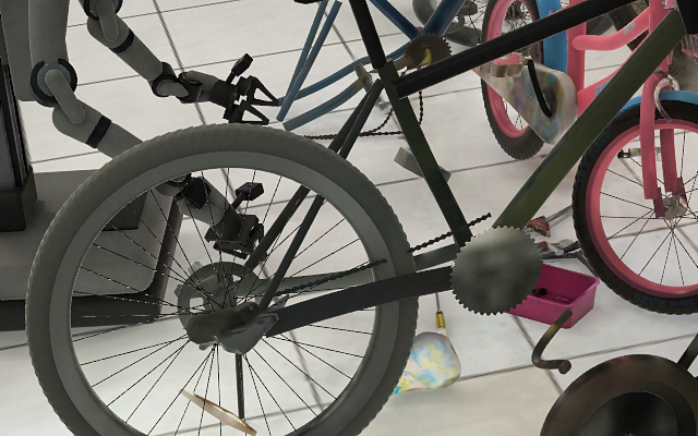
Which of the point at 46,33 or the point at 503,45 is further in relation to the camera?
the point at 46,33

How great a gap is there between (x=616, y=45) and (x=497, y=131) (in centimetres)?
68.2

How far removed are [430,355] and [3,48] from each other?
106.4 cm

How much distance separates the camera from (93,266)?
4.079m

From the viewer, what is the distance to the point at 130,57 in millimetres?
4409

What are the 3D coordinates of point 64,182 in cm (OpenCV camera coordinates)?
(-62.3, -7.8, 441.3)

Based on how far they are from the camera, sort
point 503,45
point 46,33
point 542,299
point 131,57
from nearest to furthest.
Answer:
point 503,45, point 46,33, point 542,299, point 131,57

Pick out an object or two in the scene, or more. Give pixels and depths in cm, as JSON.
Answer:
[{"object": "dark bike", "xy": [597, 120], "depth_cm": 355.1}]

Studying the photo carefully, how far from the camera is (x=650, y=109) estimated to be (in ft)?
13.004

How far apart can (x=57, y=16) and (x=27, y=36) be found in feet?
0.830

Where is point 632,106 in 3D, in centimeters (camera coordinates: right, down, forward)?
(57.5, -22.7, 408.6)

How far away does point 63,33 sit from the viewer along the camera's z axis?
378.6 cm

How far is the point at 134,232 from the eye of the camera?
13.676 ft

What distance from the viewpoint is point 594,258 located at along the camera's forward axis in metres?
4.107

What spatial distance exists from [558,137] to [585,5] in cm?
90.7

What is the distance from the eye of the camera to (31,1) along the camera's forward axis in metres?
3.781

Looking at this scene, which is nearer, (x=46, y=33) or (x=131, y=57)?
(x=46, y=33)

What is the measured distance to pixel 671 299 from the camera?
13.245 feet
